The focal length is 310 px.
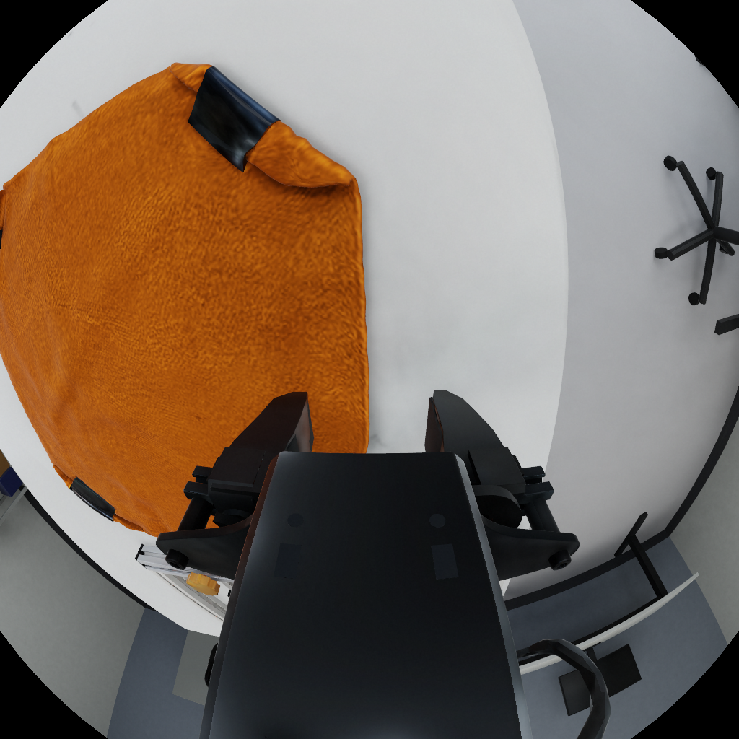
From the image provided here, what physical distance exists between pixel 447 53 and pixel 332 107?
2.07 inches

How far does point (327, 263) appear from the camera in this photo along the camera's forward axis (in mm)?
111

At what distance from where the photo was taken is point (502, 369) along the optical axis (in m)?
0.137

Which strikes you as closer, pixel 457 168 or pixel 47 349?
pixel 457 168

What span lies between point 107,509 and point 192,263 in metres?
0.248

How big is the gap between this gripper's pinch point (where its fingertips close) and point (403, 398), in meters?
0.033

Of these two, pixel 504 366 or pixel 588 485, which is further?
pixel 588 485

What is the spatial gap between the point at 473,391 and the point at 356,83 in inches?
5.60

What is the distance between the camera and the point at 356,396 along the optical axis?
137 millimetres

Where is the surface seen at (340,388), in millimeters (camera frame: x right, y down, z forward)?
(-13, 8, 136)

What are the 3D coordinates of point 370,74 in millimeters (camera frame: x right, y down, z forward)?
(0, -110, 80)

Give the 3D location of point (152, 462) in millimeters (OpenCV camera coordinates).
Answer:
(-139, 60, 161)

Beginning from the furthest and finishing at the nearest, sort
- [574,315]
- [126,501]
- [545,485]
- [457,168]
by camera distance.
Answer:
[574,315], [126,501], [457,168], [545,485]

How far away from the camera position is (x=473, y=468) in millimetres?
71

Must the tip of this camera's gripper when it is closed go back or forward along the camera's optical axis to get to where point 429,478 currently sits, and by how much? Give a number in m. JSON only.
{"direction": "back", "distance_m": 0.076}

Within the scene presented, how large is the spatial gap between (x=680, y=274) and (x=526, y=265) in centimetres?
142.5

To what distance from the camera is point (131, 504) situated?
0.184 m

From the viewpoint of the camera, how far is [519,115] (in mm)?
85

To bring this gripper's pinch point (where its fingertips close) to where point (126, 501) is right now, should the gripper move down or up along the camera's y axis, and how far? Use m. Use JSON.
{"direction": "down", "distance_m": 0.093}

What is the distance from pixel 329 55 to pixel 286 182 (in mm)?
58

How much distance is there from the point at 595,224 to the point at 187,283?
1.094 meters

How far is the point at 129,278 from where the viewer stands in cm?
10.9

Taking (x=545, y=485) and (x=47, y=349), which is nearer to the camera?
(x=545, y=485)

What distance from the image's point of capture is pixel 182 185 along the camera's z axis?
0.307 feet

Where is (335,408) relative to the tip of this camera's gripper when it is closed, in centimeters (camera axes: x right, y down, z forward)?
(-1.5, 0.3, 2.7)

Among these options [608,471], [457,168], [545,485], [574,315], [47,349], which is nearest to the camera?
[545,485]

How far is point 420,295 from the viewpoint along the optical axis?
121 mm
